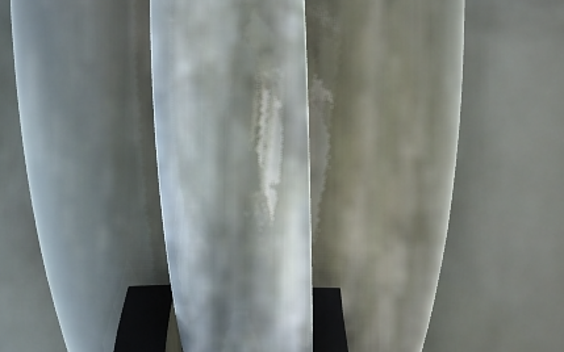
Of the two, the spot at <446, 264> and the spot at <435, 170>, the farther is the spot at <446, 264>.
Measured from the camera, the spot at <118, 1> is 120 mm away.
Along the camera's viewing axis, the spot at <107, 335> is 132 mm out.
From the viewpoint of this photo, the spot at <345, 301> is 127 mm away.
